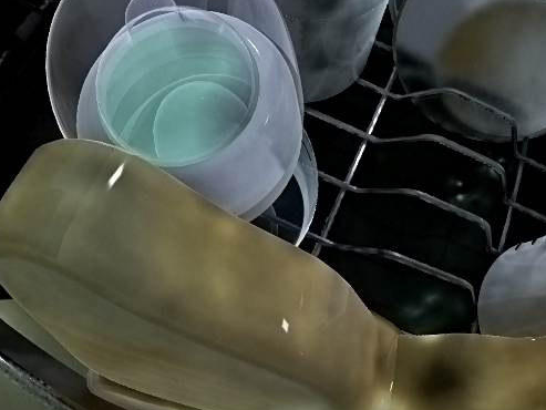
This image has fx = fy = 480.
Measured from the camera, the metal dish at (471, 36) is 205mm away.
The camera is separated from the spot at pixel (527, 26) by 192mm.
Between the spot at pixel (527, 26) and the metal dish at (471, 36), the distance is 29mm.
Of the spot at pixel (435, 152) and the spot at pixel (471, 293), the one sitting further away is the spot at pixel (435, 152).
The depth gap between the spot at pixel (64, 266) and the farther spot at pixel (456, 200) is 225mm.
